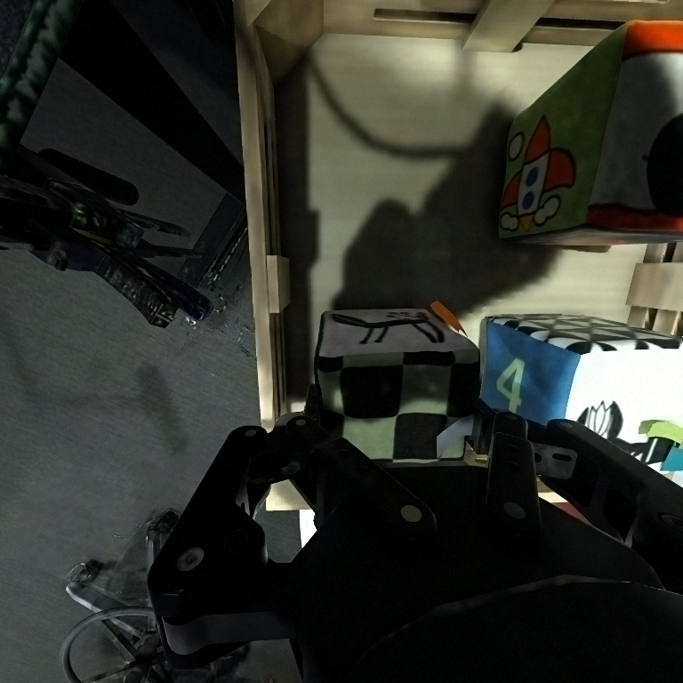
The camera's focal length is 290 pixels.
How far apart are the surface at (291, 555) and the swivel chair seen at (117, 612) in real space, point to point? Report lengths in cm. Round it.

I get 58 centimetres.

Could you check if the swivel chair seen at (117, 612) is closer to the camera than 50 centimetres? Reply YES or NO.

NO.

How do the surface at (169, 544) and the surface at (300, 508) compare, which is closer to the camera?

The surface at (169, 544), by the look of it.

Looking at this photo, what's the depth of the surface at (582, 437)? Report lengths in cm. Round it.

The camera is 10 centimetres from the surface at (582, 437).

distance camera the surface at (385, 497)
Report lengths in cm. Round it.

I'd estimate 7 centimetres.

Let me know the depth of the surface at (485, 264). Report lengths in cm. Round it.

Depth: 21 centimetres.

Distance of the surface at (291, 555) from the lens? Report lengths in cm. Round it.

Roughly 120 centimetres.

The surface at (334, 107) — depth? Report lengths in cm. Round it.

18 centimetres from the camera.

